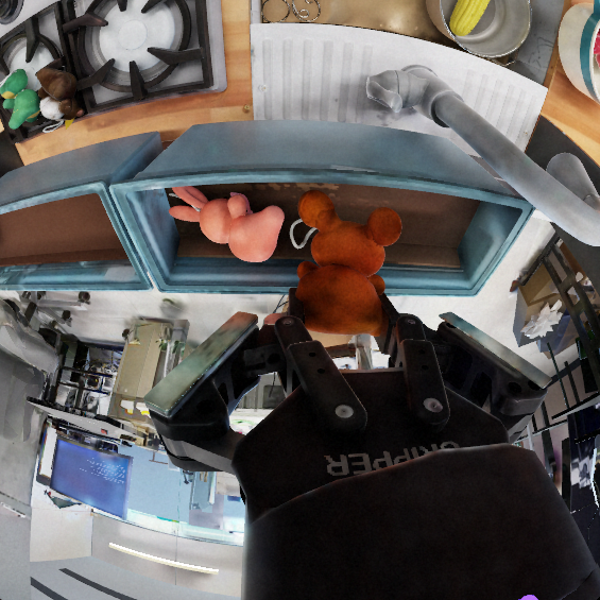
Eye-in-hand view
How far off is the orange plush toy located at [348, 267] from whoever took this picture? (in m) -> Approximately 0.141 m.
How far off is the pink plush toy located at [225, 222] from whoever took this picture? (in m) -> Approximately 0.182 m.
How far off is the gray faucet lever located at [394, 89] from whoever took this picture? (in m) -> Approximately 0.180 m.
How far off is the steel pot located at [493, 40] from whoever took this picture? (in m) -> Approximately 0.209 m.
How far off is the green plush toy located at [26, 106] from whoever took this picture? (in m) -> Approximately 0.153 m.
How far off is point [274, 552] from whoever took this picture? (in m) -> Approximately 0.035 m.
